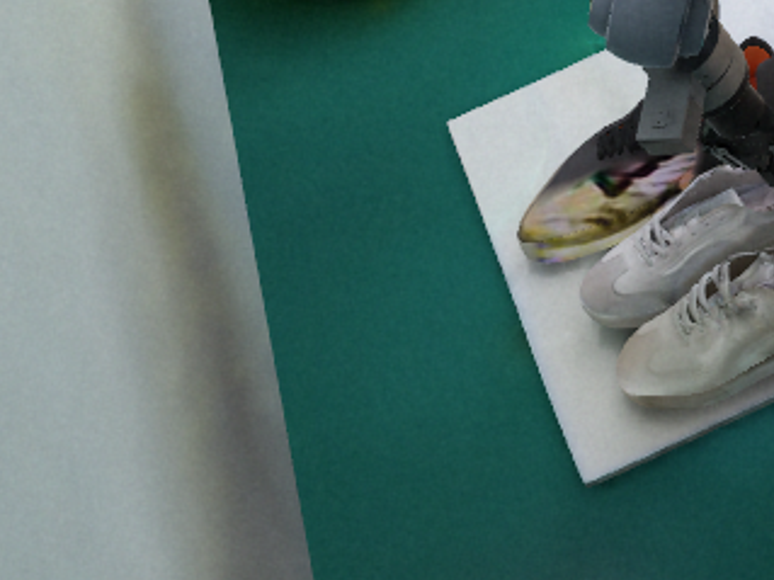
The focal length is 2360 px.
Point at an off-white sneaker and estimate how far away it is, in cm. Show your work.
Location: (719, 348)
Edges: (717, 264), (767, 376)
Apparent size = sqrt((767 - 717)**2 + (376 - 264)**2) = 123 px
Physical size ~ 10.7 cm
Depth = focal length * physical size / apparent size = 2360 * 10.7 / 123 = 205.3 cm
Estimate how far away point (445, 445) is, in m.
2.138
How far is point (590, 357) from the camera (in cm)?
214.8
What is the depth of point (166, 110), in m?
3.029
